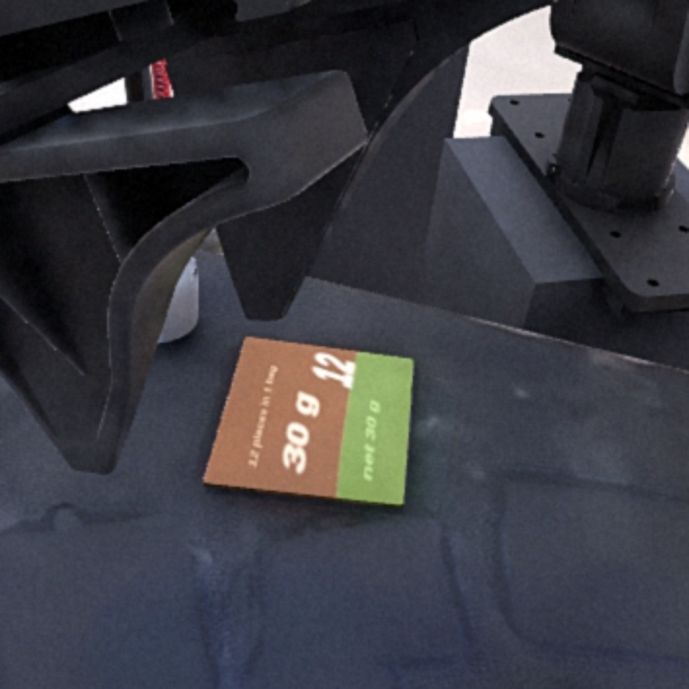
proximity winner the surface at x=429, y=250 vs the green brown medicine carton at x=312, y=417 = the green brown medicine carton at x=312, y=417
distance from camera to the surface at x=493, y=197 = 51.1 centimetres
depth separation the surface at x=39, y=413 to the surface at x=312, y=388 = 18.1 centimetres
depth to the surface at x=680, y=102 = 44.3 centimetres
depth to the surface at x=137, y=359 = 16.7 centimetres
the green brown medicine carton at x=312, y=417 ↔ the surface at x=137, y=359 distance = 20.3 centimetres
